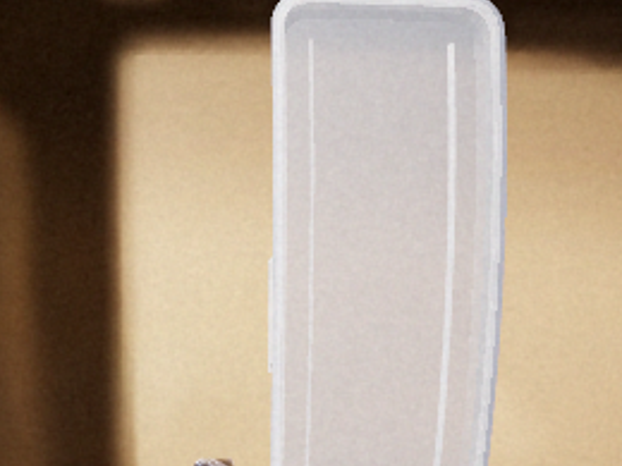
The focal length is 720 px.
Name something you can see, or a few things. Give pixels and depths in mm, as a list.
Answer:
- clear plastic box [415, 428]: 150 mm

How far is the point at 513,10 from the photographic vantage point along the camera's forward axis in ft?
0.549

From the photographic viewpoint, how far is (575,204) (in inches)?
6.76

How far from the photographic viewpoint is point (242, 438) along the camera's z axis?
6.91 inches

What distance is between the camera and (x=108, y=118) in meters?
0.169

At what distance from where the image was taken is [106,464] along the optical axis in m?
0.176

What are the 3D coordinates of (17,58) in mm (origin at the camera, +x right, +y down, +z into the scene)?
(-73, -46, 167)

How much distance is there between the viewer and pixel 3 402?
174mm

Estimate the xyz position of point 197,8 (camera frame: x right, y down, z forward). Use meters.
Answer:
(-0.026, -0.055, 0.167)

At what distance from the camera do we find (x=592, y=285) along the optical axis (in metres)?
0.174

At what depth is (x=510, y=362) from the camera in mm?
175
